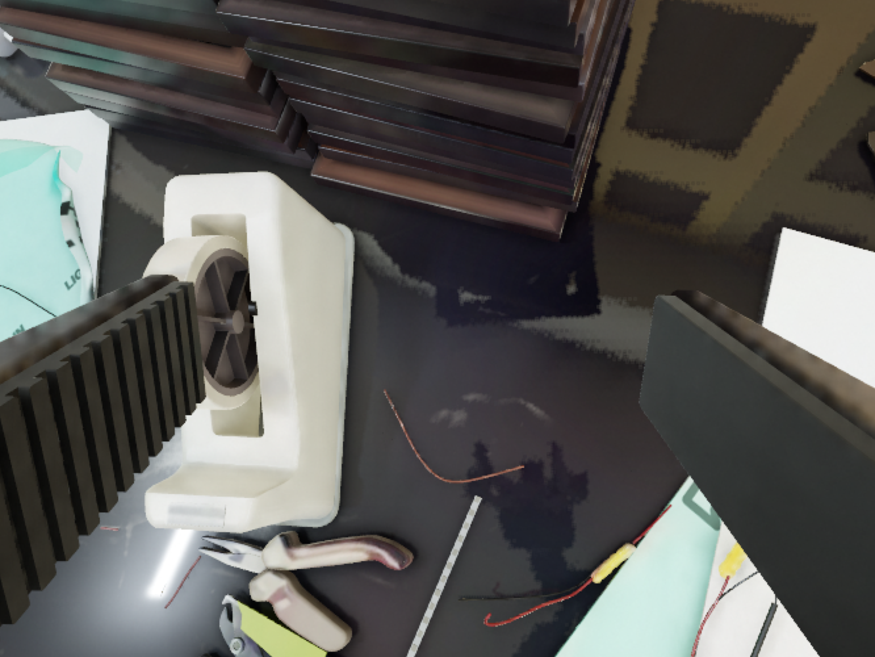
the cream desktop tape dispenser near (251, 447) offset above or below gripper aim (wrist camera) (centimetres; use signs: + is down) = +13.2
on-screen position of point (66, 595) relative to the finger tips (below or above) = below
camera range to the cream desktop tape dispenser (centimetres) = 32.5
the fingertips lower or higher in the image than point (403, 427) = higher
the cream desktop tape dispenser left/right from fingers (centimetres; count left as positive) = +10.1
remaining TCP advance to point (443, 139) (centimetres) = 25.2
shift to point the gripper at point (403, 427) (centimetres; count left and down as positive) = +2.1, +14.6
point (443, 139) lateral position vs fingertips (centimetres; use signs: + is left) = -0.5
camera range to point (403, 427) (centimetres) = 37.7
